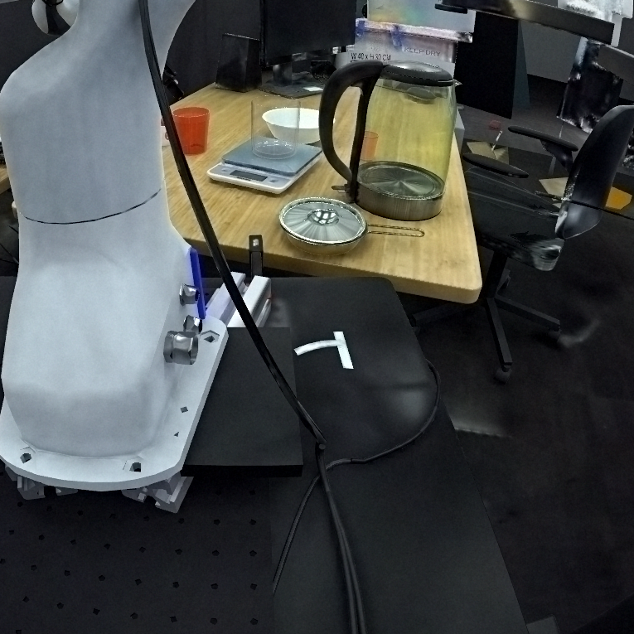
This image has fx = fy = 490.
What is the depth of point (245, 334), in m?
0.41
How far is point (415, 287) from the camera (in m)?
0.61
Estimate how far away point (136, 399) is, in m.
0.28
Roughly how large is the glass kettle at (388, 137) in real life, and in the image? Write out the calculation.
Real span ≈ 20.6 cm
Opposite edges: (318, 127), (451, 147)
Apparent span = √((451 - 318)² + (147 - 127)²) = 134 px
